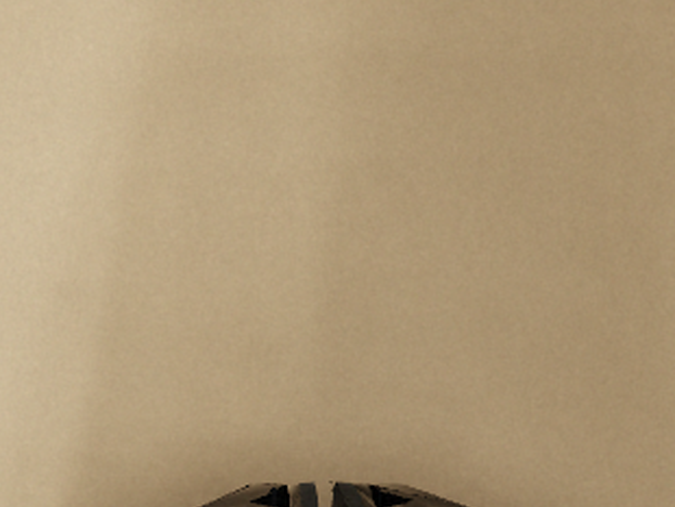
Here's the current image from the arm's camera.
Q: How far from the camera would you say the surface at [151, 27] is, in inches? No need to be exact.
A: Approx. 6in.
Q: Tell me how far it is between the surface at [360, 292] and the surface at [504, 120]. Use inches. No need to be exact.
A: Approx. 1in.
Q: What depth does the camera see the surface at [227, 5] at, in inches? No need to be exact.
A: Approx. 6in.
